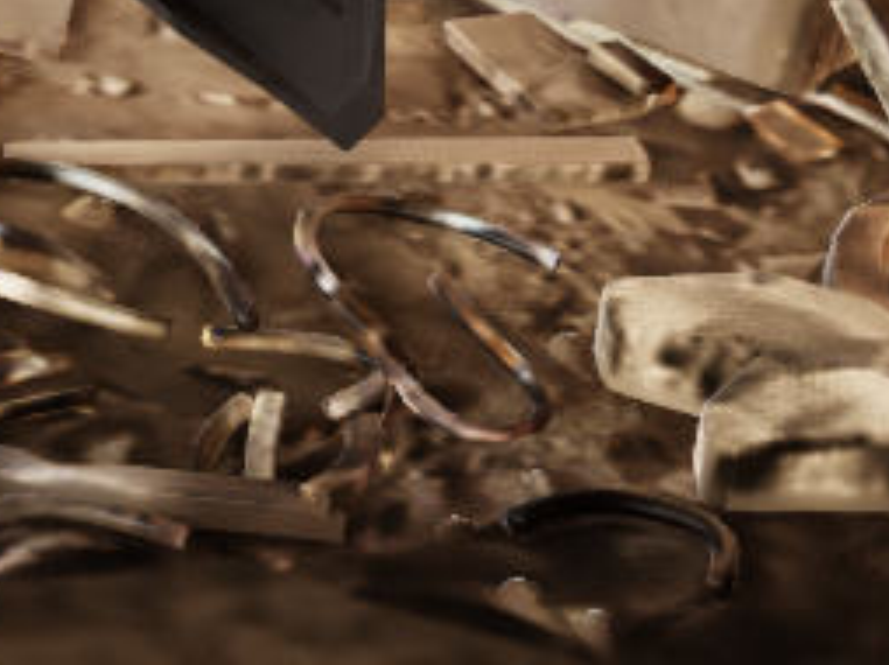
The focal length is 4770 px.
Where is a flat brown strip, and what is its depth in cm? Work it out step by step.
Pixel: (547, 162)
Edges: (63, 162), (650, 158)
Apparent size = √((650 - 63)² + (162 - 158)²) = 587 px
Real size ≈ 13.8 cm
Distance = focal length × real size / apparent size = 4770 × 13.8 / 587 = 112.1 cm
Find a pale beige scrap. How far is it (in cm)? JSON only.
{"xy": [715, 348], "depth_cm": 99.9}
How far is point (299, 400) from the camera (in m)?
1.00
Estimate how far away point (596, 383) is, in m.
1.01
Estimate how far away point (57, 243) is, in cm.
105.1
